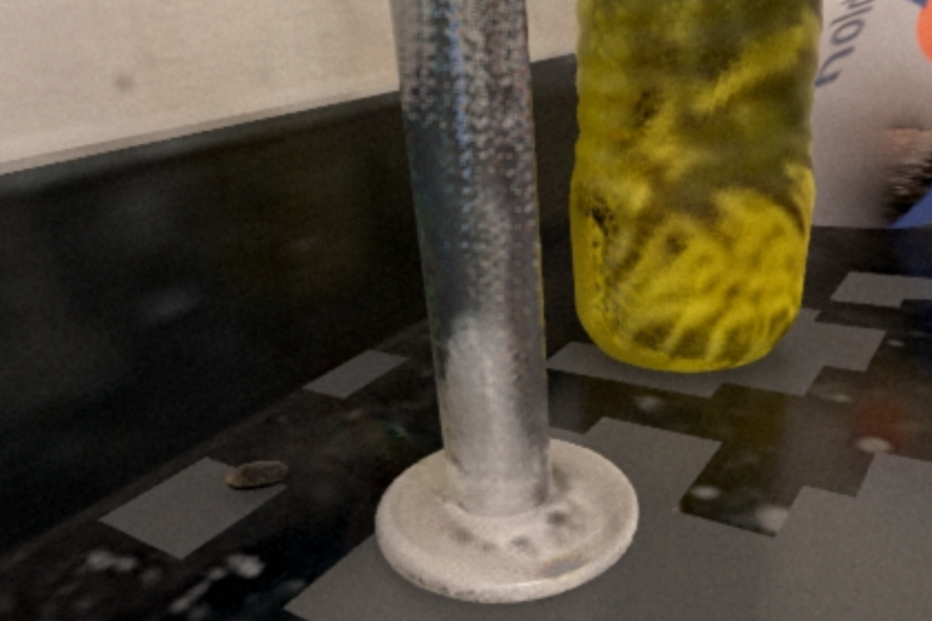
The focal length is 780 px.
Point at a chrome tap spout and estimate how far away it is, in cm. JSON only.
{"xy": [487, 247], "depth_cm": 12.3}
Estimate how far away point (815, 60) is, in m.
0.185
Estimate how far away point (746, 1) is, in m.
0.168
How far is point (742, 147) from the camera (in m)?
0.182
